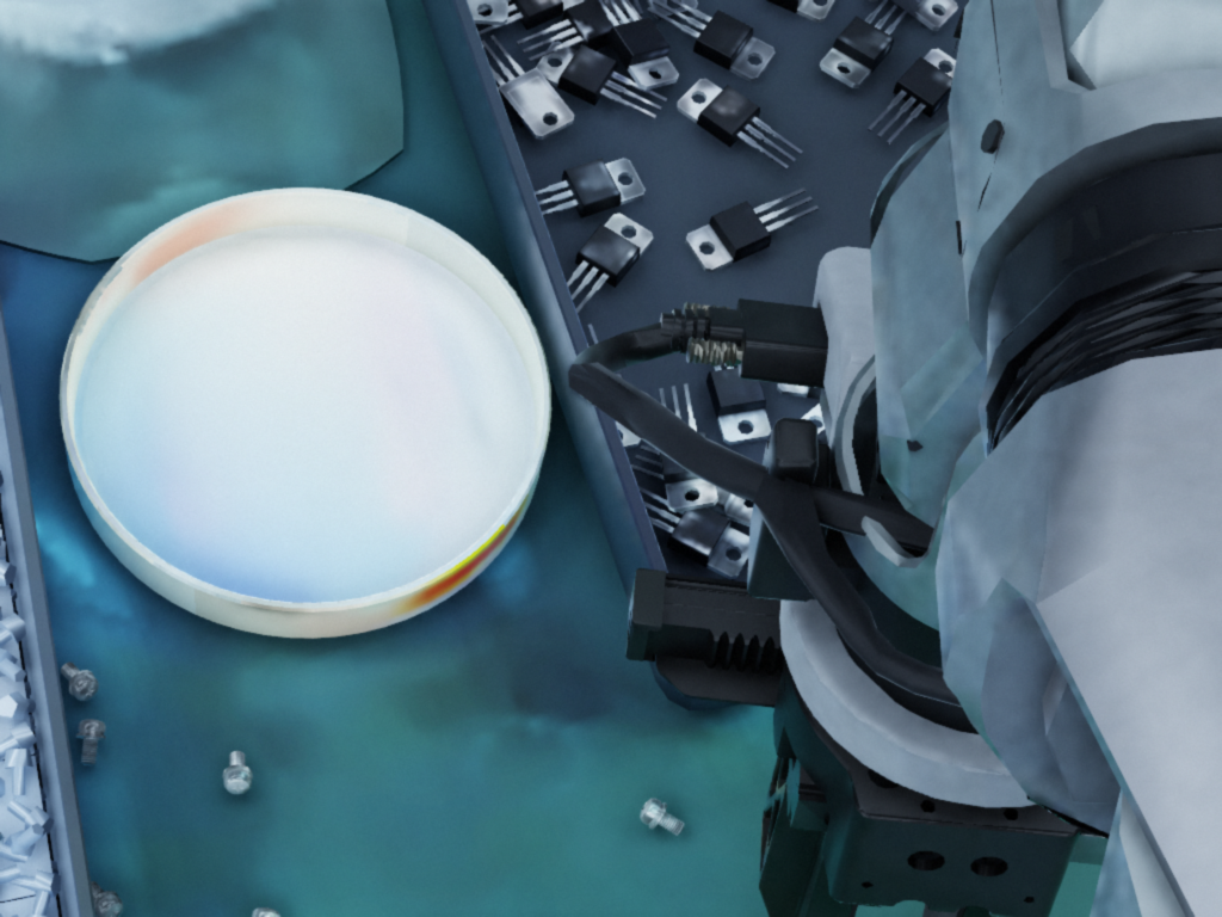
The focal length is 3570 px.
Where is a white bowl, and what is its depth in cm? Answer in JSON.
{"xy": [344, 475], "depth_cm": 71.8}
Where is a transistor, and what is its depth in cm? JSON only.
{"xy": [722, 36], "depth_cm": 77.4}
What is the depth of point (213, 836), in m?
0.68
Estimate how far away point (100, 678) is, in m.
0.69
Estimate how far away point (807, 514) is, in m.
0.52
